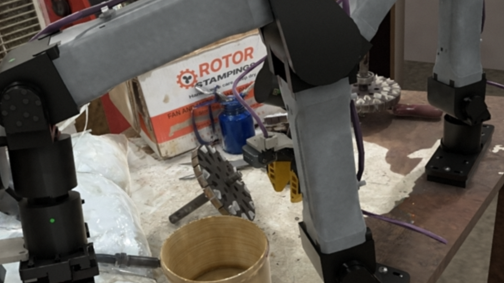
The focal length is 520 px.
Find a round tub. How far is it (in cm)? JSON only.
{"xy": [221, 282], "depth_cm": 63.4}
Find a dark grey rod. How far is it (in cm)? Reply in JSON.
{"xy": [129, 262], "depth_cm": 76.4}
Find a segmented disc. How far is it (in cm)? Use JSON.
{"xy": [206, 171], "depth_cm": 83.4}
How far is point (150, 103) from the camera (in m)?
1.082
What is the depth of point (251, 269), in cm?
64.7
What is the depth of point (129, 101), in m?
1.076
